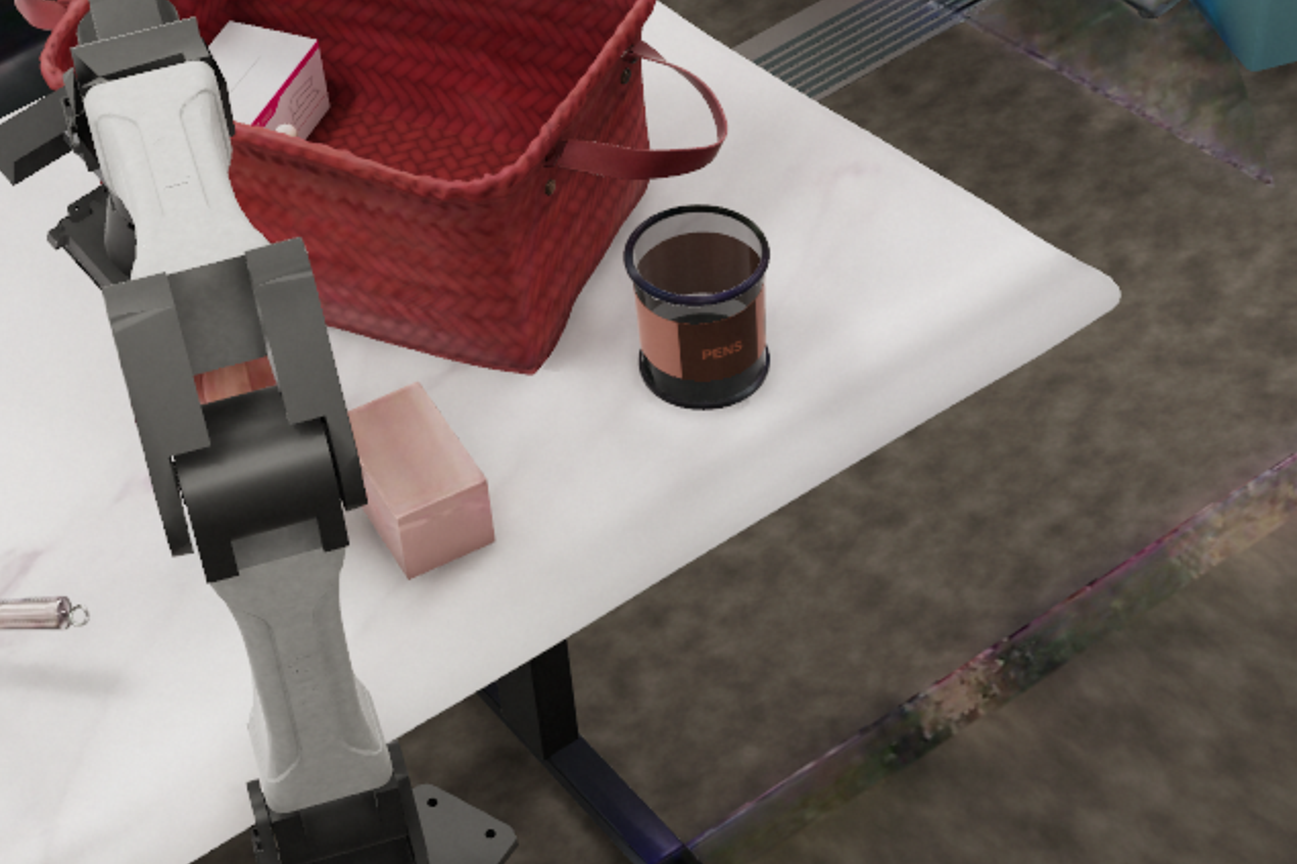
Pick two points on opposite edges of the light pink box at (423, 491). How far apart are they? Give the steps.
True size: about 11.3 cm
Edge pixels: (381, 396), (453, 559)
Size in the image = sqrt((453 - 381)^2 + (559 - 396)^2) = 178 px
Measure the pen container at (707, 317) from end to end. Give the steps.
True size: about 13.2 cm
Edge pixels: (696, 204), (696, 410)
Size in the image = 410 - 204 = 206 px
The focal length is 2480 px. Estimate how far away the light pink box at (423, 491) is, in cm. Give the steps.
Depth = focal length * true size / size in the image = 2480 * 11.3 / 178 = 157.4 cm
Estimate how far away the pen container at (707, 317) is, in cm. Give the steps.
Depth = focal length * true size / size in the image = 2480 * 13.2 / 206 = 158.9 cm
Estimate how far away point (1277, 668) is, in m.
2.255
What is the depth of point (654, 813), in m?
2.203
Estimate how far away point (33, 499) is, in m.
1.619
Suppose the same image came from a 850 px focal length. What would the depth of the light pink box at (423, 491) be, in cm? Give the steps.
Depth = focal length * true size / size in the image = 850 * 11.3 / 178 = 54.0 cm
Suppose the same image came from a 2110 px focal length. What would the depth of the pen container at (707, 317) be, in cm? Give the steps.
Depth = focal length * true size / size in the image = 2110 * 13.2 / 206 = 135.2 cm
